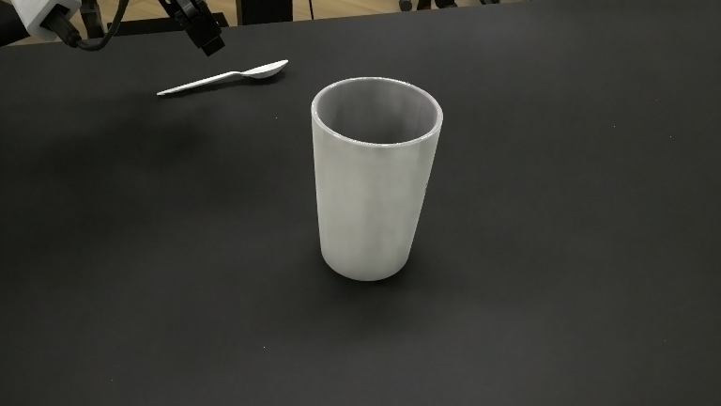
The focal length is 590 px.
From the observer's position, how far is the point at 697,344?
0.412 meters

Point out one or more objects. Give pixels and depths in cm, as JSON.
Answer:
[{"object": "white mug", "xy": [371, 120], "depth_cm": 43.1}, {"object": "white utensil", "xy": [269, 69], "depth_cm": 66.8}]

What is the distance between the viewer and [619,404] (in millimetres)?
373

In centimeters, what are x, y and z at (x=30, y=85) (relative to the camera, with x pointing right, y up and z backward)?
(-34.6, 12.3, -62.1)

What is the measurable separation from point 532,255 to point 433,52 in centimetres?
35.1

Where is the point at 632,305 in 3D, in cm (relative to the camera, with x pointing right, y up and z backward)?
(20.0, -7.6, -43.6)

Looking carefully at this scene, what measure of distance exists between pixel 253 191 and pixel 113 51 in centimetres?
31.2

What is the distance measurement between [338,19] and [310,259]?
44.5 centimetres

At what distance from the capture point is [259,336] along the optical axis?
397 millimetres

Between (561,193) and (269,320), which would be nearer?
(269,320)

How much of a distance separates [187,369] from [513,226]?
28.0 centimetres

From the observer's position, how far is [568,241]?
48.6cm

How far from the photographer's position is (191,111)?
601mm

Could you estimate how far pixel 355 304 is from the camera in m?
0.423

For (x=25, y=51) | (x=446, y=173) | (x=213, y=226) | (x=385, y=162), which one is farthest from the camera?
(x=25, y=51)

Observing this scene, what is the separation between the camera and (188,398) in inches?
14.15

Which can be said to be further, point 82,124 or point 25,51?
point 25,51

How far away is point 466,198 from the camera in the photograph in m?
0.520
